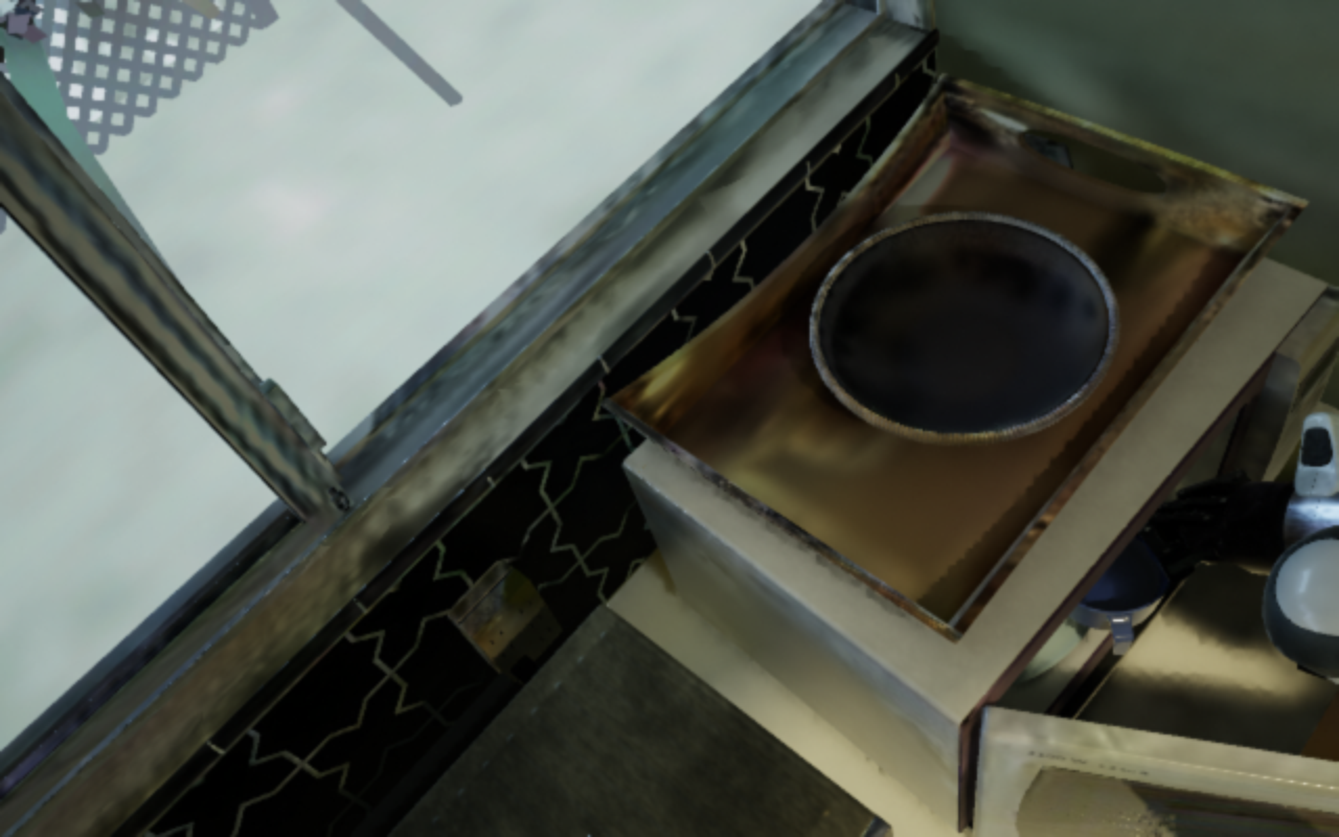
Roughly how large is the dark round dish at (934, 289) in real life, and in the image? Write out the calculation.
Real size ≈ 25.0 cm
Edge pixels: (810, 328), (1119, 328)
Size in pixels = 1119 - 810 = 309 px
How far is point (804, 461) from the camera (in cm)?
92.3
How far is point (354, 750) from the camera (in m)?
1.012
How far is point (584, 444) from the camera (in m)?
1.061
